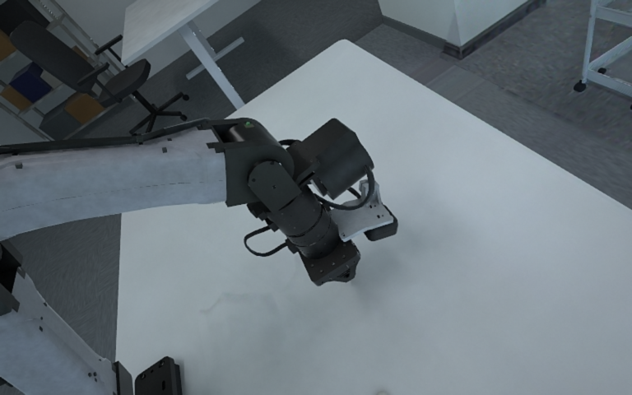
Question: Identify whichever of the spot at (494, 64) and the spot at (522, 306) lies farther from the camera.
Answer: spot at (494, 64)

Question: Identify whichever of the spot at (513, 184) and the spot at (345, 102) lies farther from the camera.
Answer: spot at (345, 102)

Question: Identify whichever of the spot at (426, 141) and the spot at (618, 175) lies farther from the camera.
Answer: spot at (618, 175)

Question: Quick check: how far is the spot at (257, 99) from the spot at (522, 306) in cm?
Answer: 85.5

